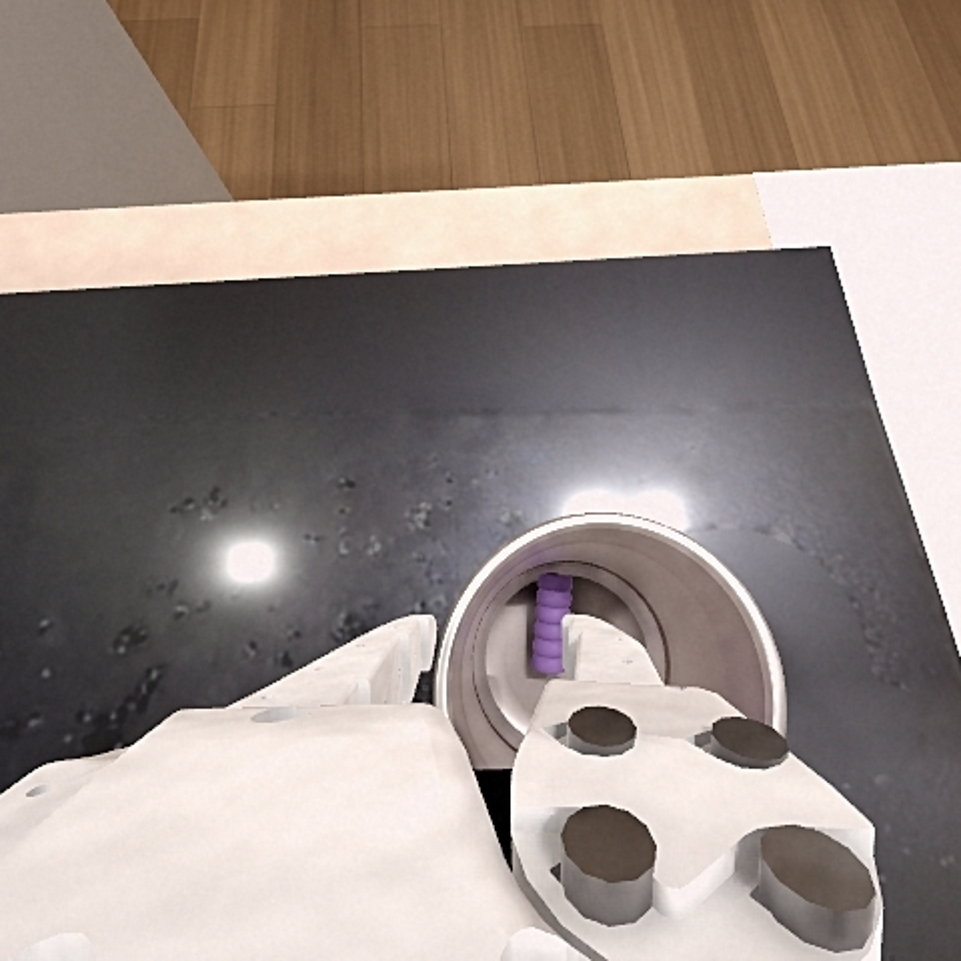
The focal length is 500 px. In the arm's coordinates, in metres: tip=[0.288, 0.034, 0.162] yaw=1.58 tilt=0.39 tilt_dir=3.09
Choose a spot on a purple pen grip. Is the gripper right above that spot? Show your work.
Purple pen grip: at (549, 629)
Where the gripper would land: (498, 622)
Gap right in the picture ≈ 0.020 m
Gap up in the picture ≈ -0.003 m
Picture right, in the arm's axes = (cos(yaw), sin(yaw)) = (cos(1.58), sin(1.58)) = (-0.009, 1.000)
Picture up, in the arm's axes = (-sin(yaw), cos(yaw)) = (-1.000, -0.009)
Move = gap right × picture right + gap up × picture up = 0.020 × (-0.009, 1.000) + (-0.003) × (-1.000, -0.009) = (0.003, 0.020) m
New position = tip + move = (0.288, 0.034) + (0.003, 0.020) = (0.291, 0.054) m
Length of the move = √(0.003² + 0.020²) = 0.02022 m
Lined up (within 0.02 m)? 0.02022 ≥ 0.02, so no
